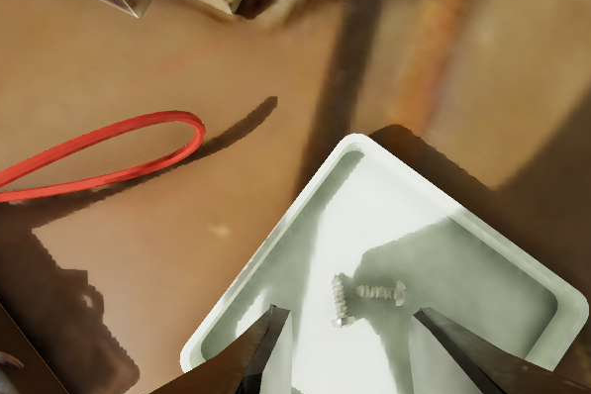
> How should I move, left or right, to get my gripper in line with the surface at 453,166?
Right.
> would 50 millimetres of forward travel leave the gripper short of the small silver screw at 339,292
No.
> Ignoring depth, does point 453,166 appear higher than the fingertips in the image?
Yes.
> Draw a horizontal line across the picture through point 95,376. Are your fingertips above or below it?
Above.
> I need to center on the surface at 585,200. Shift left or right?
Right.
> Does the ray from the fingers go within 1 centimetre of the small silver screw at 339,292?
No.
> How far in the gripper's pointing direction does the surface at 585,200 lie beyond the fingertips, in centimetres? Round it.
4 centimetres.
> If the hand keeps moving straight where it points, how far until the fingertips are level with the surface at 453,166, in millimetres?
52 millimetres.
